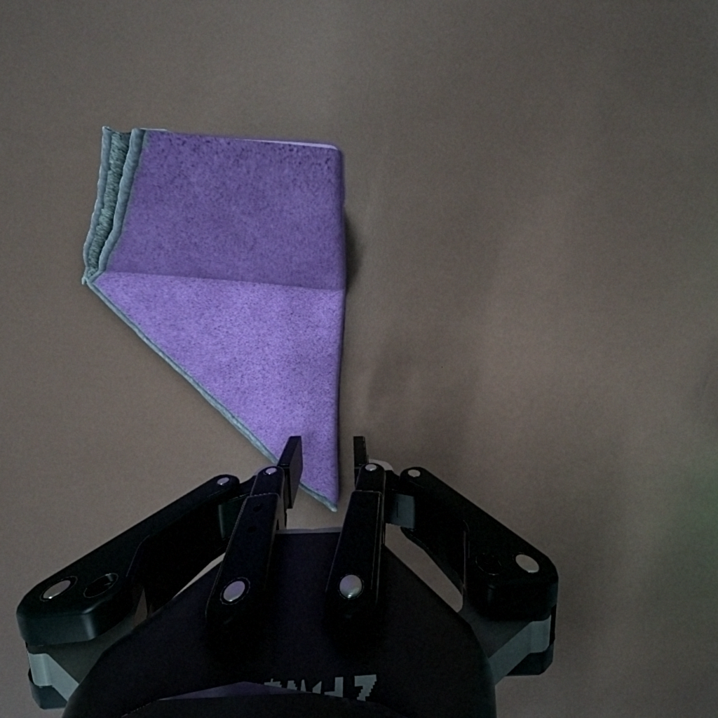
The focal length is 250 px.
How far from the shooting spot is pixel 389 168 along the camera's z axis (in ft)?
0.563

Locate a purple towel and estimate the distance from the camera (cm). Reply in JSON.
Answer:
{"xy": [210, 286], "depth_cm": 16.4}

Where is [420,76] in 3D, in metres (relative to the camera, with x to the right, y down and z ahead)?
(0.041, -0.188, 0.167)

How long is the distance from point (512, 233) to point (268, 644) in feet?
0.780

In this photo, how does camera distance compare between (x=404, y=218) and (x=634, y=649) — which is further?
(x=634, y=649)

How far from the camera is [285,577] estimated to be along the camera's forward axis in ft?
0.222

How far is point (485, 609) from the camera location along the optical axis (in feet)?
0.206

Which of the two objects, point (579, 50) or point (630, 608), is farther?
point (630, 608)

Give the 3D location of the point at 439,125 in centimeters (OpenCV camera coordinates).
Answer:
(5.5, -15.9, 17.1)

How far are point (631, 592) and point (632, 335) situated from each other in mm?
225

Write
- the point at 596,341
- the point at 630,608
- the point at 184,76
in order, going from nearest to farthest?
the point at 184,76 → the point at 596,341 → the point at 630,608

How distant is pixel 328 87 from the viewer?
0.164 metres

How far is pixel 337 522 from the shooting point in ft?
0.646

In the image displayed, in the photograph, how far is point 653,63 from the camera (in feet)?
0.567

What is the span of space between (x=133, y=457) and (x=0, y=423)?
9.0 cm

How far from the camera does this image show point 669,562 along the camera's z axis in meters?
0.218

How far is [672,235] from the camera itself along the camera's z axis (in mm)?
187

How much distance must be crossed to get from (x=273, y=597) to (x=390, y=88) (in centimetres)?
26.4
